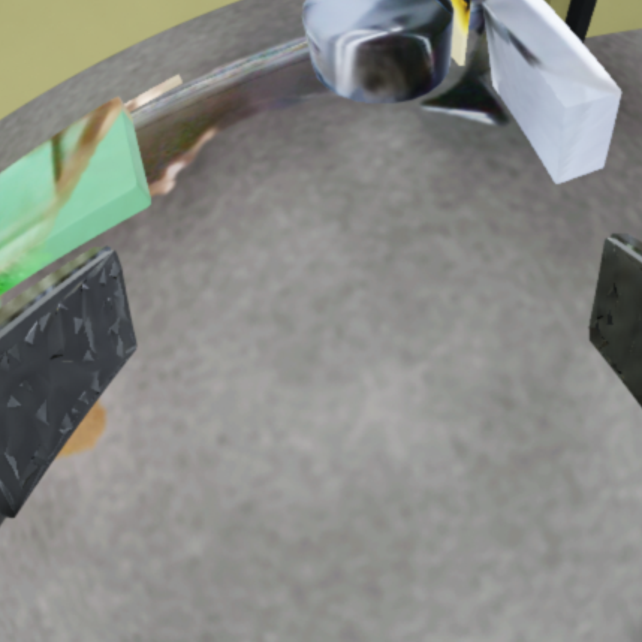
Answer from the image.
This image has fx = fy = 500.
In the real scene, the cylindrical container at (395, 51) and the green block at (69, 211) are separated by 44 centimeters, point to point.
Measured from the camera, the closer of the cylindrical container at (395, 51) and the pale grey block at (548, 90) is the pale grey block.
The green block at (69, 211) sits 43 centimeters from the camera.
The camera's distance to the surface at (527, 75) is greater than its distance to the surface at (59, 446) by 44 centimeters.
Measured from the camera, the surface at (44, 92) is 84 centimeters away.
distance from the pale grey block at (548, 90) to the surface at (59, 446) is roughly 57 centimeters
Between the surface at (425, 35) and the surface at (0, 196), the object deeper in the scene is the surface at (425, 35).
The distance separating the surface at (0, 196) and the surface at (44, 92) is roughly 55 centimeters.
